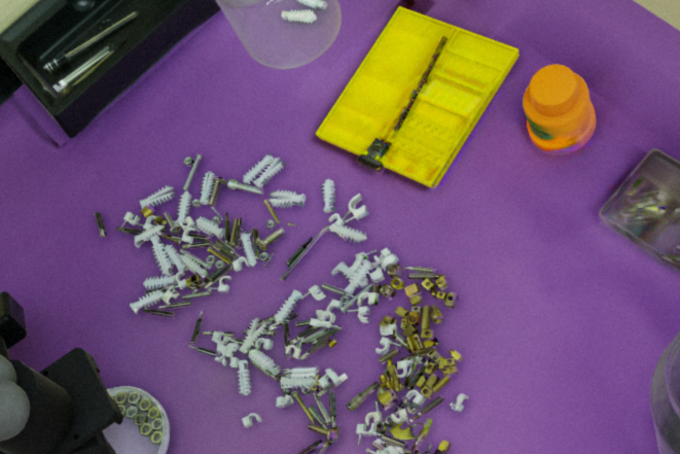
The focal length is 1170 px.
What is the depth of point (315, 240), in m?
0.95
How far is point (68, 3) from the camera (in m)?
1.08
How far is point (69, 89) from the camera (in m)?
1.07
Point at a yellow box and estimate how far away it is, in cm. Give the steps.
Position in the image: (430, 114)
Opposite edges: (370, 169), (459, 27)
Apparent span = √((459 − 370)² + (169 − 27)²) = 168 px
True span ≈ 14.7 cm
Depth = focal length × true span ÷ apparent span = 1170 × 14.7 ÷ 168 = 102.4 cm
